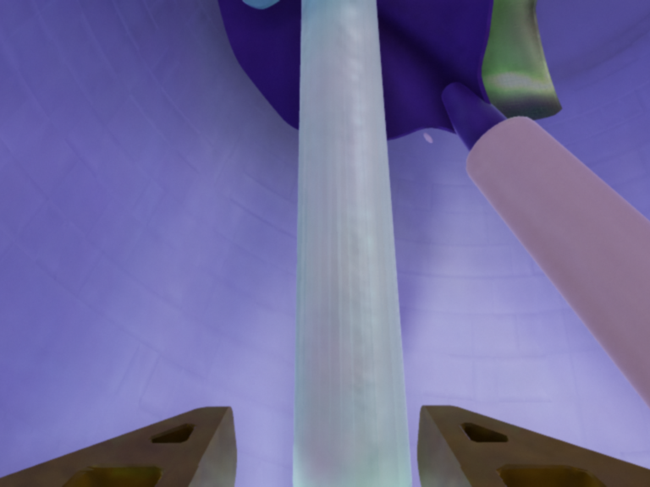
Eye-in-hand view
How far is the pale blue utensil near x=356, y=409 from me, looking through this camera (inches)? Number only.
4.0

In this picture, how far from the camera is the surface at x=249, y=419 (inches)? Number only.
5.0

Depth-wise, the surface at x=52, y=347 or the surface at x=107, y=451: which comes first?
surface at x=107, y=451

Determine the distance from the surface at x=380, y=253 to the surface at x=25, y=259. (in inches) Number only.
2.6

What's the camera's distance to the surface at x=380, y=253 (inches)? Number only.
4.1

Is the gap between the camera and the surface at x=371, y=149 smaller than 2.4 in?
nope

